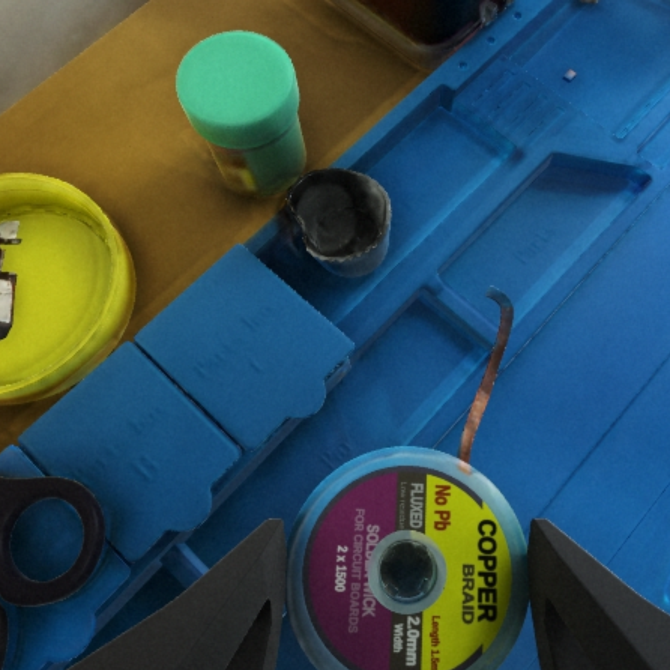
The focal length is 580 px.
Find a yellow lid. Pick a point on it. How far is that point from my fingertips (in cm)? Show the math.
Where the fingertips would meet: pixel (406, 543), depth ≈ 11.4 cm
Yellow lid: pixel (83, 313), depth ≈ 18.6 cm
Ahead = object depth - fingertip depth = 18.6 - 11.4 = 7.2 cm
Right of the fingertips ≈ -10.3 cm
Down from the fingertips ≈ -5.1 cm
Distance = √(ahead² + right² + down²) = √(7.2² + (-10.3)² + (-5.1)²) = 13.6 cm
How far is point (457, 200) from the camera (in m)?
0.199
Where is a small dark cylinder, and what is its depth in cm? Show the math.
Position in the image: (343, 242)
Edge pixels: (324, 168), (368, 273)
Size in pixels = √((368 - 324)² + (273 - 168)²) = 114 px
True size ≈ 3.5 cm
Depth = focal length · true size / size in pixels = 580 · 3.5 / 114 = 17.8 cm
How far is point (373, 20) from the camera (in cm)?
21.4
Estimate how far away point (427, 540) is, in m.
0.114
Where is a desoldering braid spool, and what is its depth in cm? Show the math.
Position in the image: (446, 613)
Edge pixels: (302, 506), (503, 495)
Size in pixels = √((503 - 302)² + (506 - 495)²) = 201 px
True size ≈ 4.1 cm
Depth = focal length · true size / size in pixels = 580 · 4.1 / 201 = 11.8 cm
